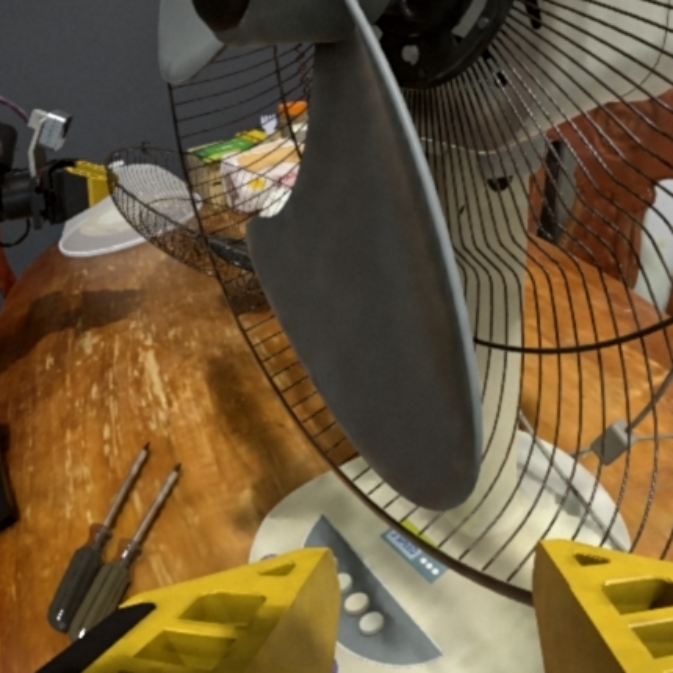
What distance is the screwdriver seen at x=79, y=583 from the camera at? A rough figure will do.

approximately 0.34 meters

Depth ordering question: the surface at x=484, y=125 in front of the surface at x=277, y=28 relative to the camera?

no

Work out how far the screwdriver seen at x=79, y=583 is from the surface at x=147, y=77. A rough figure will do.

approximately 1.59 meters

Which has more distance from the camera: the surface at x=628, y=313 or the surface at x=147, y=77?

the surface at x=147, y=77

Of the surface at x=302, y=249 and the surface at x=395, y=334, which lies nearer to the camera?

the surface at x=395, y=334

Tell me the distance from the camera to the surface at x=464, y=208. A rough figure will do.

approximately 0.21 meters

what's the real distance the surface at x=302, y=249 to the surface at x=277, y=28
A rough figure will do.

approximately 0.10 meters

